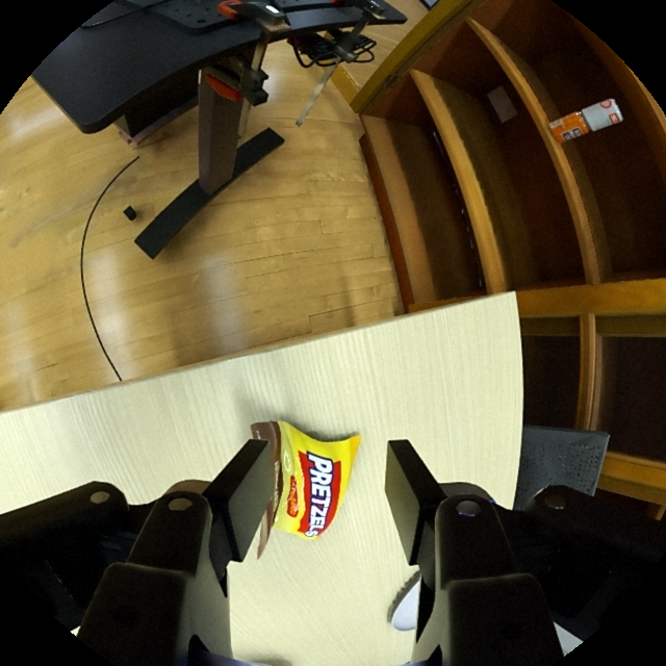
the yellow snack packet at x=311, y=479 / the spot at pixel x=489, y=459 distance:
30 cm
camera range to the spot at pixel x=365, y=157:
105 cm
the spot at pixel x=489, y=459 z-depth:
33 cm
